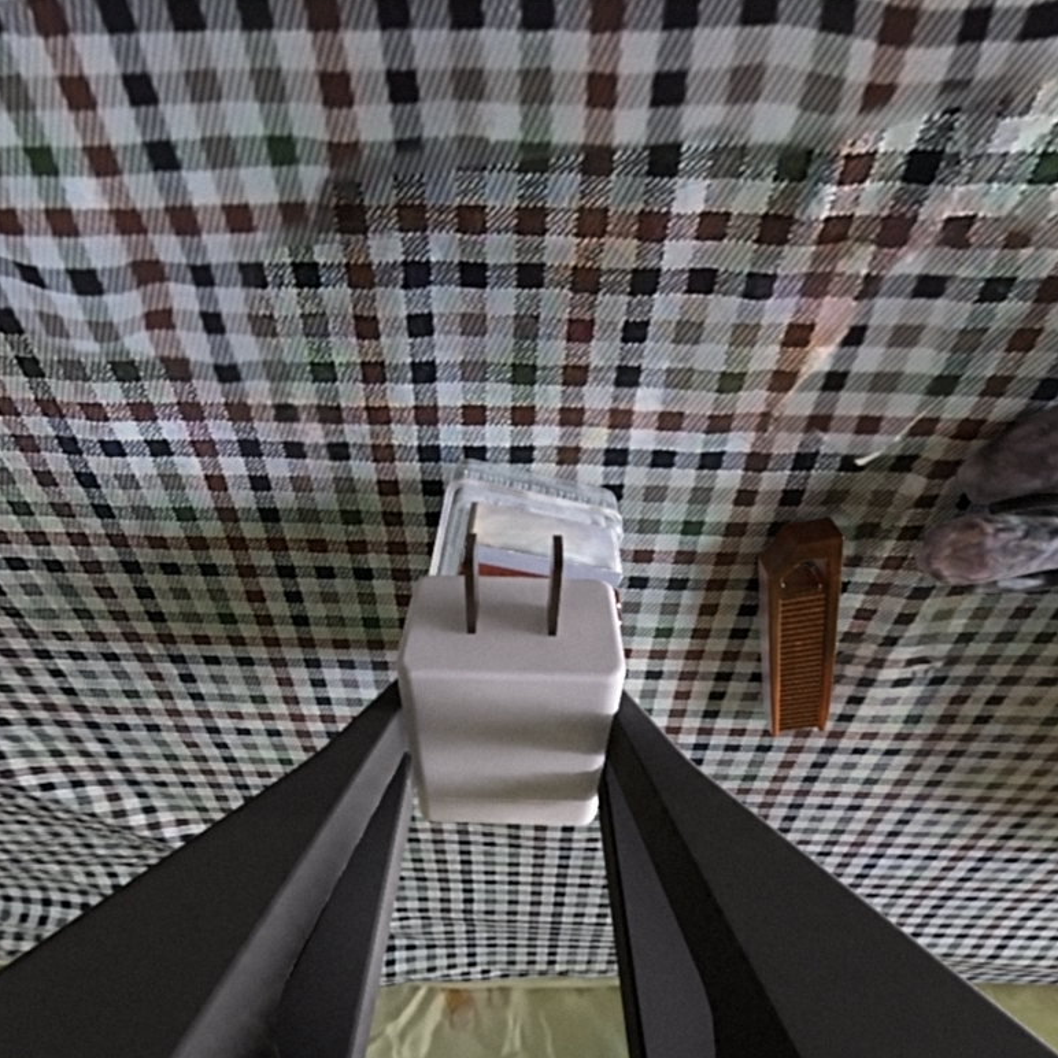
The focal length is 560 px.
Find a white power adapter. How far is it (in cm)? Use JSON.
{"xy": [485, 729], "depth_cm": 9.1}
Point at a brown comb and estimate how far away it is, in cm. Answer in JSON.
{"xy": [795, 626], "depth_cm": 19.6}
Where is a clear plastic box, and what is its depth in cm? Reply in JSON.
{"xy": [557, 500], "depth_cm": 16.4}
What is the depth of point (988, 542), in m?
0.157
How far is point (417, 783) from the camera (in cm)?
10.4
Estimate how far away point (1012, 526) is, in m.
0.153
